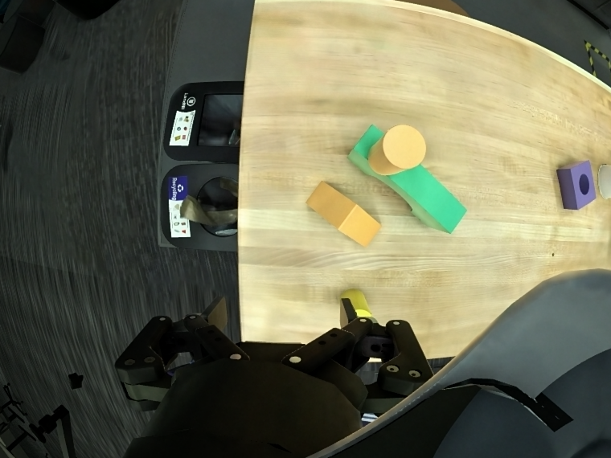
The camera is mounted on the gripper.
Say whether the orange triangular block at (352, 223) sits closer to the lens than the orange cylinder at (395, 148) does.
No.
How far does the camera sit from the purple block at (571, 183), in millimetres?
305mm.
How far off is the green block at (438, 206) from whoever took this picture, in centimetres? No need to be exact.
28cm.
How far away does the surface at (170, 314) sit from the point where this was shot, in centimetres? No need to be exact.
146cm.
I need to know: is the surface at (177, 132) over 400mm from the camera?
Yes.
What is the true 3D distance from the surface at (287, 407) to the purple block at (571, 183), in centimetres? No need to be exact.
54cm.
